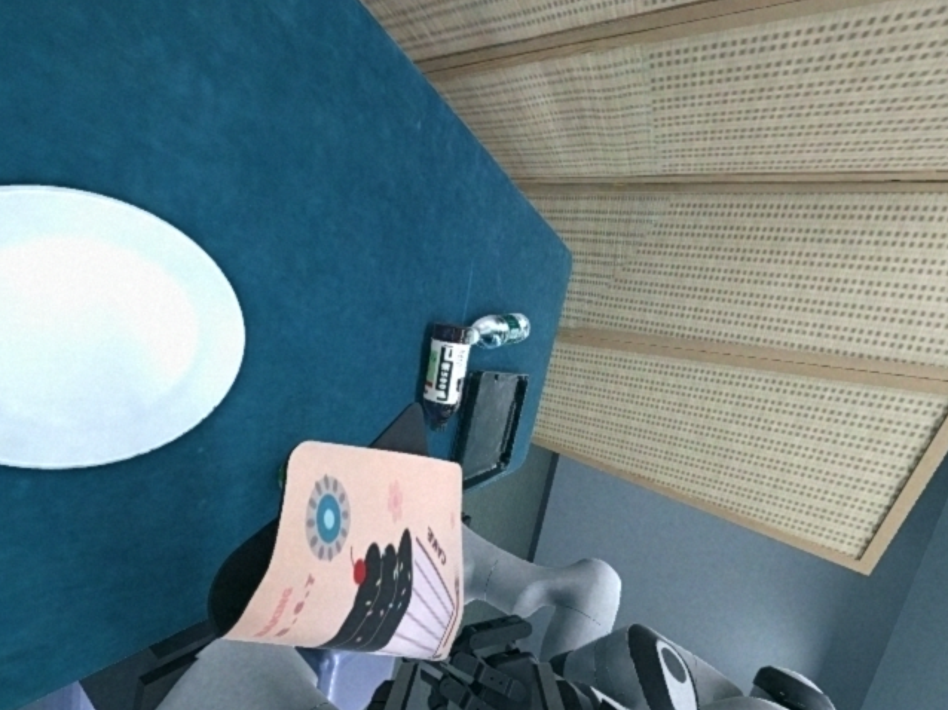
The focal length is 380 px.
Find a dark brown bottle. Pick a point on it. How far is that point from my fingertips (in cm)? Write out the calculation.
Where the fingertips would meet: pixel (475, 698), depth ≈ 13.5 cm
Dark brown bottle: pixel (445, 364), depth ≈ 63.1 cm
Ahead = object depth − fingertip depth = 63.1 − 13.5 = 49.6 cm
Right of the fingertips ≈ -6.1 cm
Down from the fingertips ≈ -15.1 cm
Straight-line distance = √(ahead² + right² + down²) = √(49.6² + (-6.1)² + (-15.1)²) = 52.2 cm
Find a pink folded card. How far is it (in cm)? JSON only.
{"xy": [403, 581], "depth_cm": 23.5}
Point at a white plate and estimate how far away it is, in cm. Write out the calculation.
Location: (17, 297)
Edge pixels: (78, 190), (78, 467)
Apparent size = 467 − 190 = 277 px
Real size ≈ 20.3 cm
Distance = focal length × real size / apparent size = 380 × 20.3 / 277 = 27.8 cm
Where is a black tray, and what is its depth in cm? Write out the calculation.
Location: (483, 437)
Edge pixels: (475, 487), (499, 371)
Apparent size = √((499 − 475)² + (487 − 371)²) = 118 px
Real size ≈ 28.4 cm
Distance = focal length × real size / apparent size = 380 × 28.4 / 118 = 91.5 cm
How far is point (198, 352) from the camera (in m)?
0.35
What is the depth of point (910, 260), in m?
0.92
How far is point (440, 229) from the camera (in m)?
0.61
